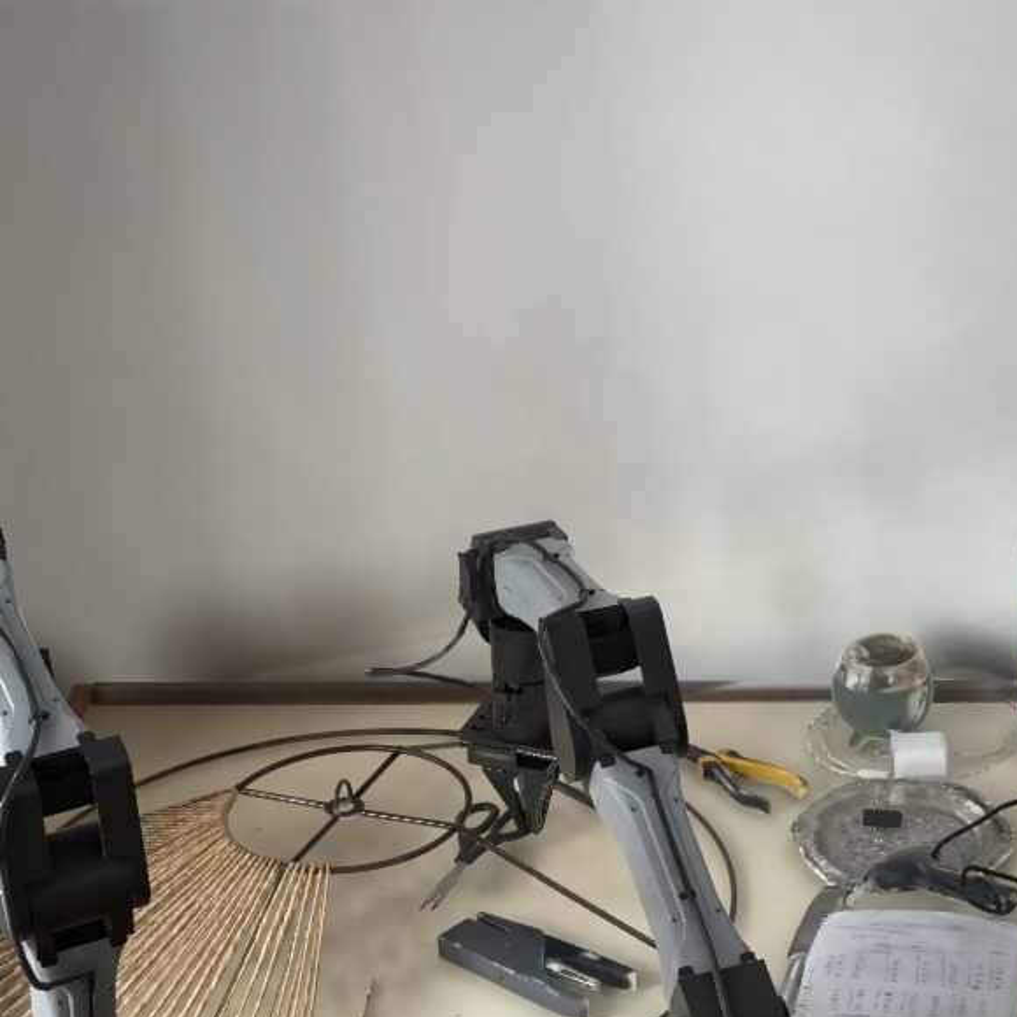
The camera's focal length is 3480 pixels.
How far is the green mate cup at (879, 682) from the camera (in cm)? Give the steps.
Physical span ≈ 9.7 cm
Endpoints: (865, 634), (896, 734)
Span in the image = √((896 − 865)² + (734 − 634)²) = 105 px
Depth = focal length × physical span ÷ span in the image = 3480 × 9.7 ÷ 105 = 321.5 cm
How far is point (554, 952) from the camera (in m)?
2.775
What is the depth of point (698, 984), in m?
2.479
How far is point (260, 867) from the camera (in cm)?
276.1
